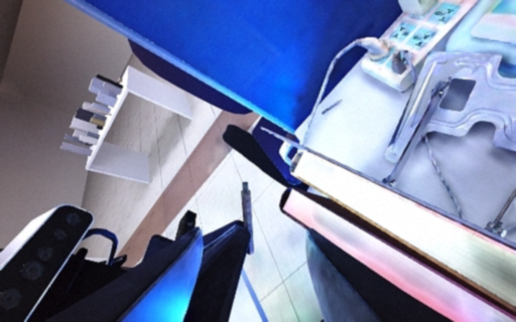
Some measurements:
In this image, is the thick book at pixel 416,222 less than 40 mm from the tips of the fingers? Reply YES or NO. NO
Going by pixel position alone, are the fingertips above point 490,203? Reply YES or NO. NO
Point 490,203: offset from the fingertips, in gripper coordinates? right 280 mm, down 69 mm, forward 169 mm
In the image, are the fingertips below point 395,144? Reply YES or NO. YES
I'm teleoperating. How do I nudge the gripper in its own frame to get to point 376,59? right 204 mm, up 110 mm, forward 351 mm
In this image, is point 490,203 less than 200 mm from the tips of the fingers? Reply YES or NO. NO
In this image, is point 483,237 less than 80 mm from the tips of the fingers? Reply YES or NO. NO
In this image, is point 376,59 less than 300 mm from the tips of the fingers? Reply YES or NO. NO
